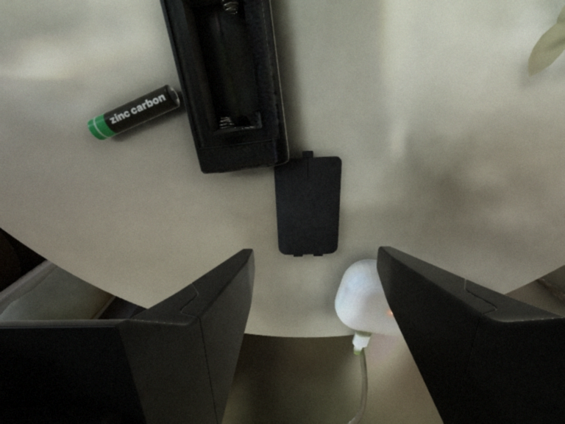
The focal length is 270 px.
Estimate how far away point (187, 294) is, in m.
0.07
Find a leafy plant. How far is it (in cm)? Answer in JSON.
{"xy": [552, 44], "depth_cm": 10.2}
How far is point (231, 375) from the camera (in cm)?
7.9
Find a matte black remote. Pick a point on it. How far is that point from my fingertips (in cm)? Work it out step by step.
Where the fingertips would meet: pixel (315, 260), depth ≈ 11.0 cm
Matte black remote: pixel (229, 121), depth ≈ 12.4 cm
Forward = object depth - fingertip depth = 12.4 - 11.0 = 1.4 cm
Right of the fingertips ≈ -3.8 cm
Down from the fingertips ≈ -6.0 cm
Straight-line distance = √(forward² + right² + down²) = √(1.4² + (-3.8)² + (-6.0)²) = 7.2 cm
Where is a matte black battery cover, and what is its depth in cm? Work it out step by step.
Pixel: (297, 211)
Edges: (276, 203), (339, 203)
Apparent size = 339 - 276 = 63 px
Real size ≈ 3.5 cm
Depth = focal length × real size / apparent size = 270 × 3.5 / 63 = 15.0 cm
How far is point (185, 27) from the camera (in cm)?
10.2
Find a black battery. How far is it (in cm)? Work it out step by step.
Pixel: (157, 100)
Edges: (90, 132), (176, 93)
Apparent size = √((176 - 90)² + (132 - 93)²) = 94 px
Real size ≈ 4.5 cm
Depth = focal length × real size / apparent size = 270 × 4.5 / 94 = 12.9 cm
